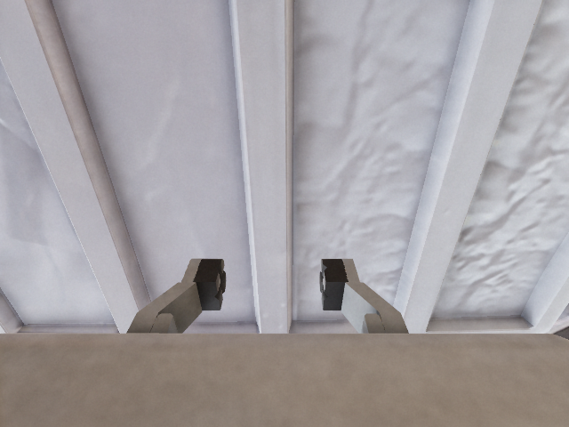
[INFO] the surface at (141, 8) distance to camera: 0.165 meters
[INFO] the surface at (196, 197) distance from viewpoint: 0.225 meters
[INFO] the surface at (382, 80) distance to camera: 0.184 meters
